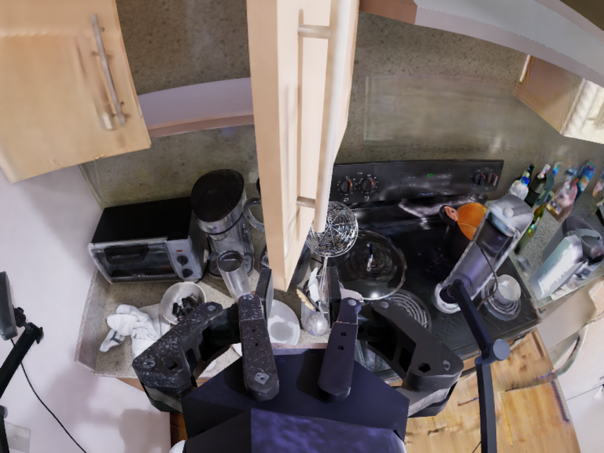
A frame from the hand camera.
Relative to the camera, the cabinet door near column 293, row 183 sits at a depth of 24.5 cm.
In camera coordinates, the toaster oven near column 120, row 222 has a depth of 89.8 cm.
The camera is separated from the coffee maker near column 224, row 197 by 82.2 cm.
Relative to the camera, the white bowl near column 171, row 292 sits at a depth of 89.6 cm.
The depth at the point at column 141, row 322 is 83.2 cm.
In this image, the depth of the wire strainer near column 319, row 303 is roughly 82.7 cm.
